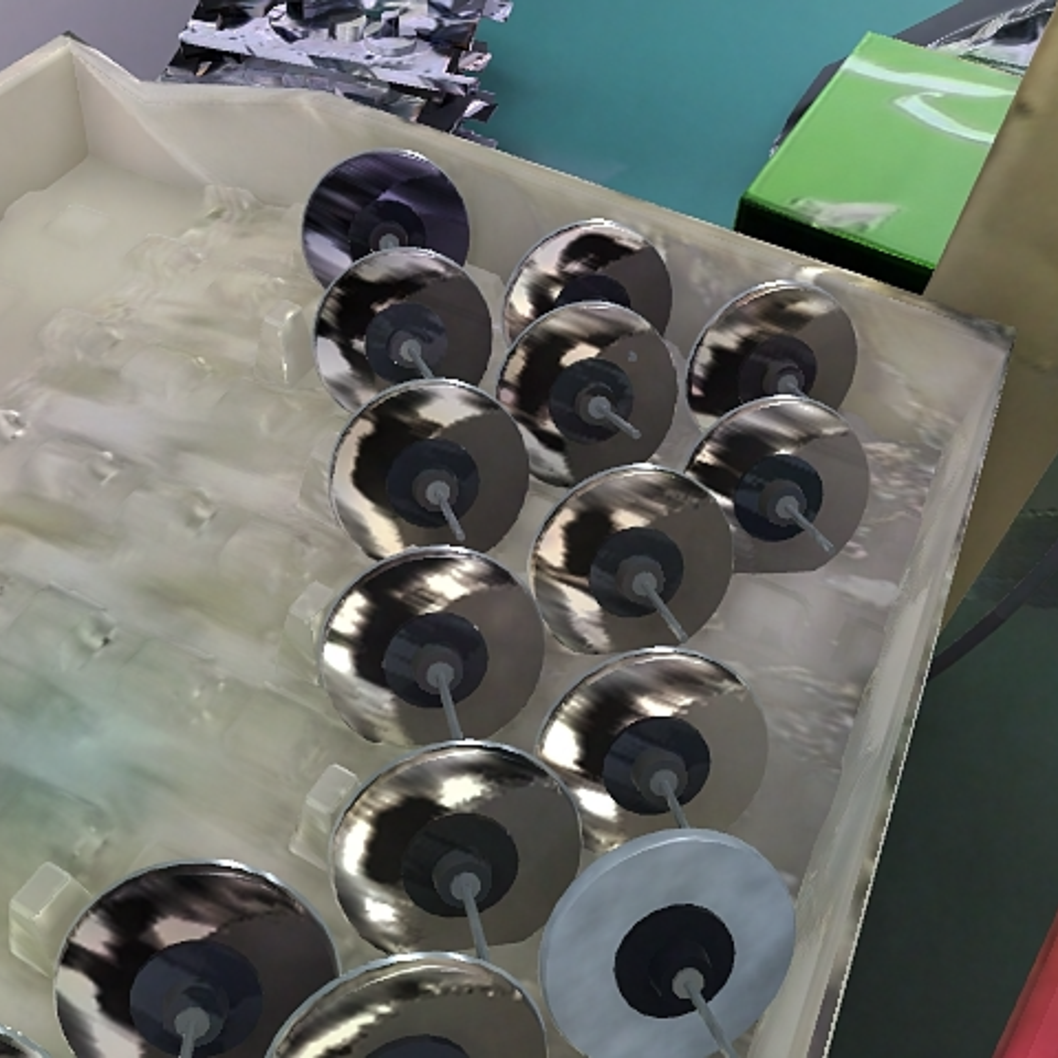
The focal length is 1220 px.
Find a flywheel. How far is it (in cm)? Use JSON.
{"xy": [510, 825], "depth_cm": 18.4}
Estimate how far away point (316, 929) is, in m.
0.168
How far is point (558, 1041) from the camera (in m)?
0.183
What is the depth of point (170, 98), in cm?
30.0
